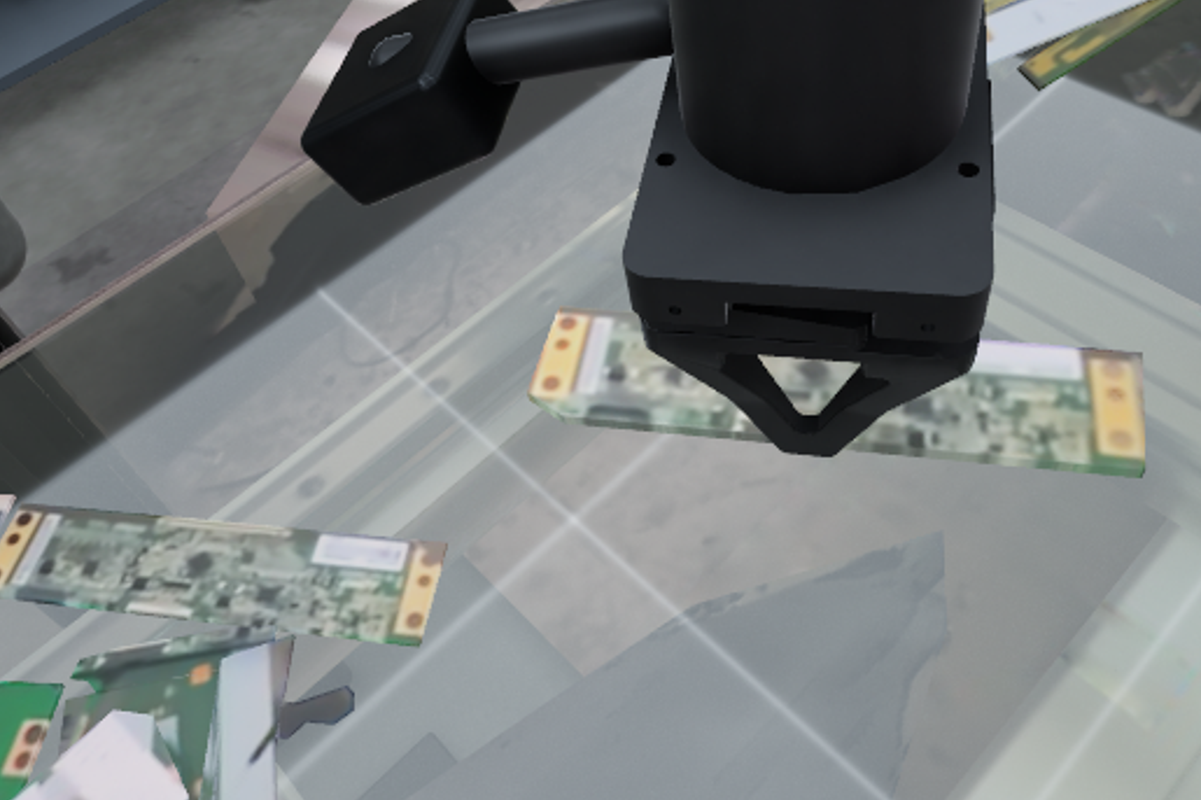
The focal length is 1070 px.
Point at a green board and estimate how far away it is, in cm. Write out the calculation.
Pixel: (136, 577)
Endpoints: (203, 622), (215, 520)
Size in the image = √((215 − 203)² + (622 − 520)²) = 103 px
Real size ≈ 3.5 cm
Distance = focal length × real size / size in the image = 1070 × 3.5 / 103 = 36.4 cm
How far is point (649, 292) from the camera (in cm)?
19.6
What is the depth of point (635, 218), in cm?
20.2
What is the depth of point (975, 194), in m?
0.194
